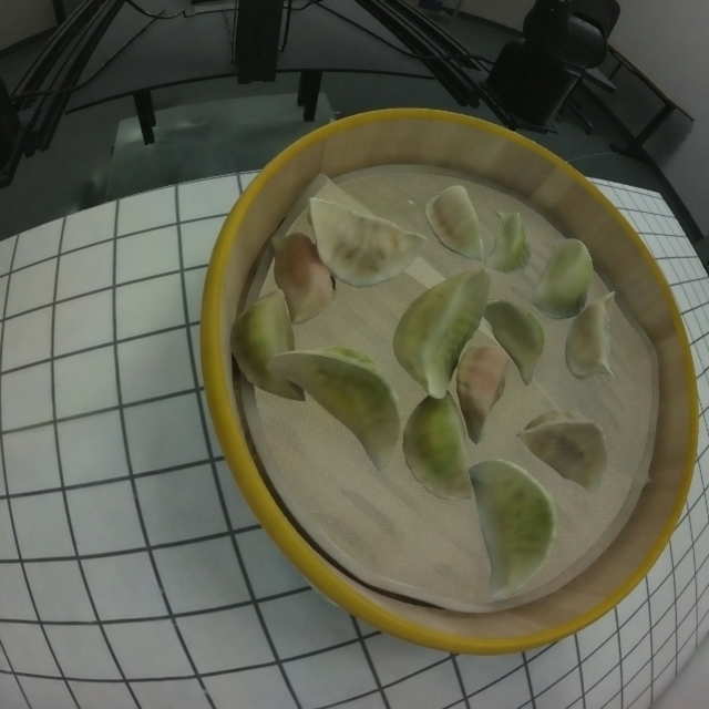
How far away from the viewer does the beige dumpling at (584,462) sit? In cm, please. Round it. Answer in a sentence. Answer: The beige dumpling at (584,462) has a depth from the camera of 15 cm.
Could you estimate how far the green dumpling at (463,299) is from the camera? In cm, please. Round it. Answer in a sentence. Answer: The camera sees the green dumpling at (463,299) at a depth of 15 cm.
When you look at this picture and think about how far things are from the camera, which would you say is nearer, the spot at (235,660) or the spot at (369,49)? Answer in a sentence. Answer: Between the spot at (235,660) and the spot at (369,49), the lens is nearest to the spot at (235,660).
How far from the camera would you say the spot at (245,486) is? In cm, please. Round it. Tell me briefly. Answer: The spot at (245,486) is at a depth of 9 cm.
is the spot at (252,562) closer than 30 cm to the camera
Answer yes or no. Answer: yes
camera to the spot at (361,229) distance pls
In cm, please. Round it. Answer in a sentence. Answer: The range from the camera to the spot at (361,229) is 15 cm.
